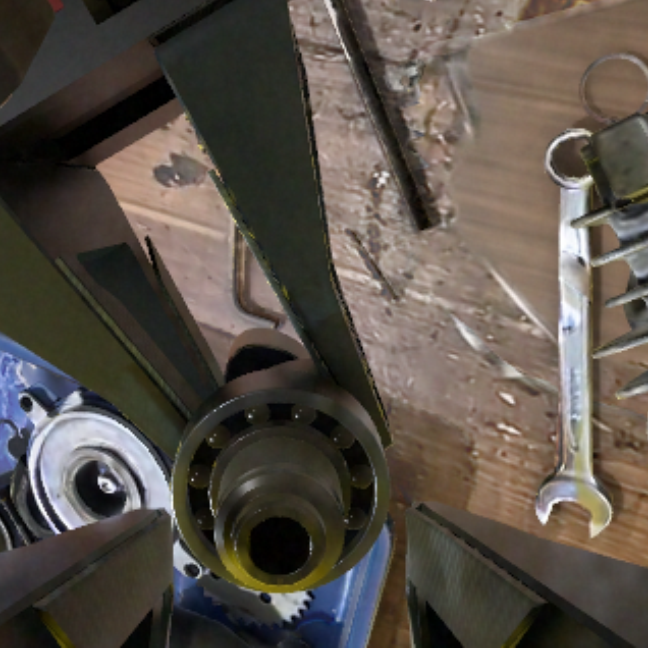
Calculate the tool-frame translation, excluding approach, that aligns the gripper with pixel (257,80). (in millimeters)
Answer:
Move 5 mm left and 66 mm up.
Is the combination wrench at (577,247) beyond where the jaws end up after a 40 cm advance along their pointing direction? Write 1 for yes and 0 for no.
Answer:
0
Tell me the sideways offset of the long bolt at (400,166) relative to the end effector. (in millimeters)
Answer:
It's 41 mm right.
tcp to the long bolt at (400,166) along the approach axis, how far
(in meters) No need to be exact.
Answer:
Roughly 0.22 m.
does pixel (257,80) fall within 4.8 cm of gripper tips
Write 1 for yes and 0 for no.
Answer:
0
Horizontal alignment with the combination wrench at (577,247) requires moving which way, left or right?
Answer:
Looks like right.
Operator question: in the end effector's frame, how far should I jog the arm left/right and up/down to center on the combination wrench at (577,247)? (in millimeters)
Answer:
You'd move 103 mm right and 10 mm up.
